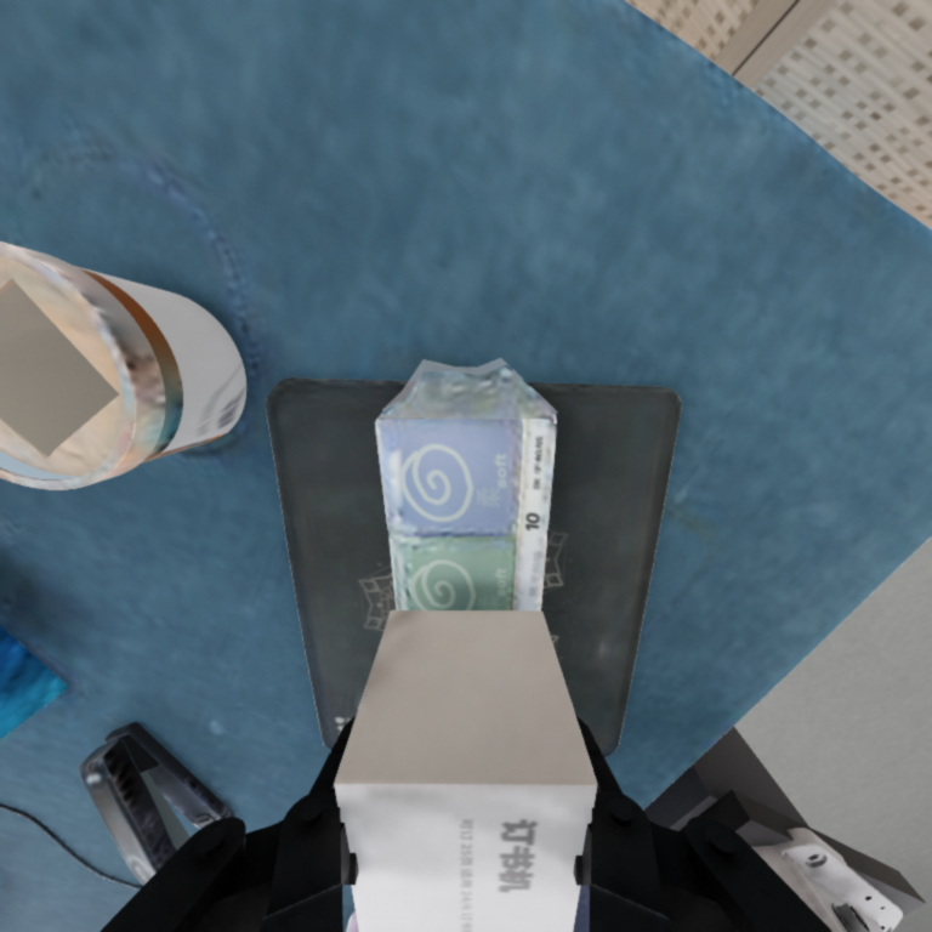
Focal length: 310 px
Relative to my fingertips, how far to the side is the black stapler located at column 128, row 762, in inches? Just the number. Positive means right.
-9.7
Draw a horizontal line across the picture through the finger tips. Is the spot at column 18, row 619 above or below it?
above
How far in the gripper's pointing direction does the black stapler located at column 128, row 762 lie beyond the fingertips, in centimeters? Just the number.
12.6
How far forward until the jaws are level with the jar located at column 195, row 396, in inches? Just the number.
0.8
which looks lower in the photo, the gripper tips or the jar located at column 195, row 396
the gripper tips
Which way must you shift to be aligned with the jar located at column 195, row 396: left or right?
left
